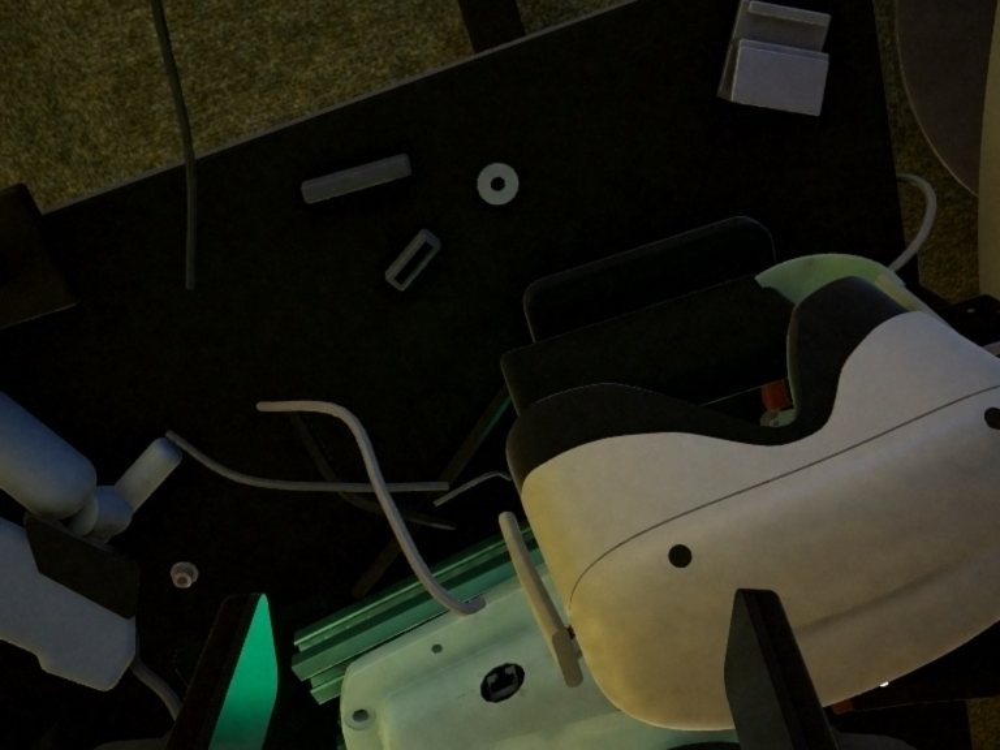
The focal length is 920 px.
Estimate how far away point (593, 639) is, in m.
0.269
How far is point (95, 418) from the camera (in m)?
0.446
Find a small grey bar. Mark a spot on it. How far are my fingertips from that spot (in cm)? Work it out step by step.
Where the fingertips would meet: pixel (500, 598), depth ~ 16.1 cm
Small grey bar: pixel (380, 171), depth ~ 40.6 cm
Forward = object depth - fingertip depth = 40.6 - 16.1 = 24.5 cm
Right of the fingertips ~ -5.2 cm
Down from the fingertips ~ -12.9 cm
Total distance = sqrt(forward**2 + right**2 + down**2) = sqrt(24.5**2 + (-5.2)**2 + (-12.9)**2) = 28.2 cm
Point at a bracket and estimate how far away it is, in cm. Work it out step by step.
Position in the image: (772, 67)
Edge pixels: (767, 108), (785, 6)
Span in the image = sqrt((785 - 767)**2 + (108 - 6)**2) = 104 px
True span ~ 4.4 cm
Distance = focal length * true span / span in the image = 920 * 4.4 / 104 = 38.9 cm
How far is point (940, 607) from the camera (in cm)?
26.9
